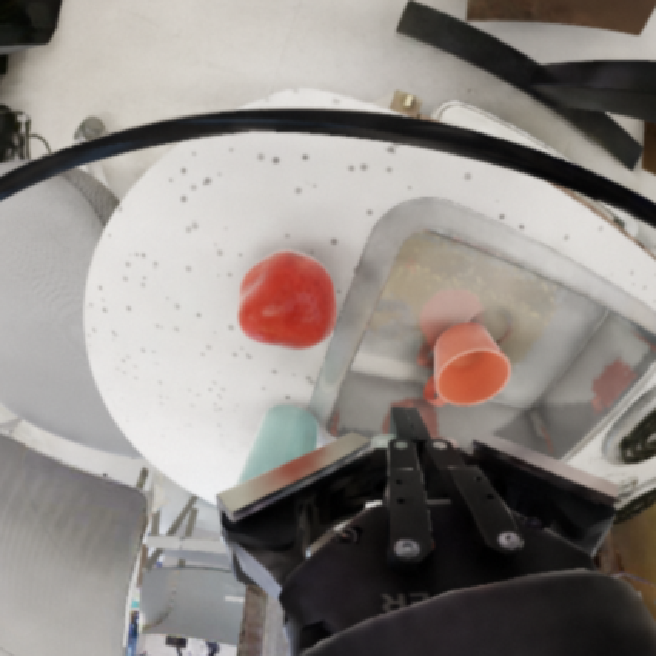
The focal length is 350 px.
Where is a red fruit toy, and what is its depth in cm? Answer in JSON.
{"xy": [267, 311], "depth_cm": 12.8}
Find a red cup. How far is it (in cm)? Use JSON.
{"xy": [485, 370], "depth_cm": 26.4}
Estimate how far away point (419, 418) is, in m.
0.15
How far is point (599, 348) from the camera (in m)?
0.25
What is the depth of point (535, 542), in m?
0.07
